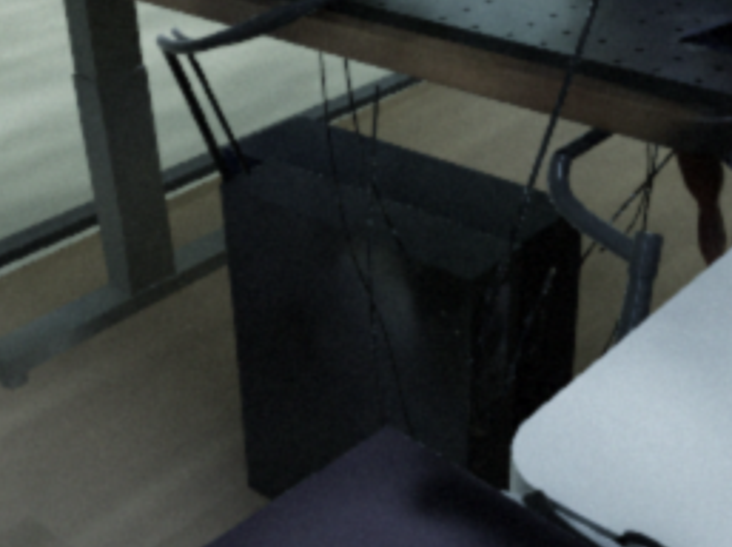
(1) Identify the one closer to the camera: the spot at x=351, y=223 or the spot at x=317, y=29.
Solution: the spot at x=317, y=29
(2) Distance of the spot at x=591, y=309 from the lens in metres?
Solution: 1.90 m
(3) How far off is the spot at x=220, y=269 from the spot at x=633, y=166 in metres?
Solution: 0.89 m
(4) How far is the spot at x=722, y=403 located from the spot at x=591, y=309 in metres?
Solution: 1.40 m
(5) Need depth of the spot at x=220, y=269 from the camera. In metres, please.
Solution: 2.03 m
